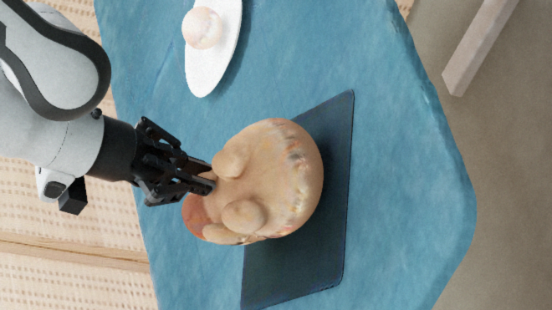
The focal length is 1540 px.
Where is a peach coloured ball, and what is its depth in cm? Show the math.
Position in the image: (196, 27)
Edge pixels: (202, 6), (202, 49)
Apparent size = 49 − 6 = 43 px
Real size ≈ 6.4 cm
Distance from the camera = focal length × real size ÷ apparent size = 1540 × 6.4 ÷ 43 = 229.2 cm
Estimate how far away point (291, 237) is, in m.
1.979
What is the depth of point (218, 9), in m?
2.330
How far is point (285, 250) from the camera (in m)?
1.989
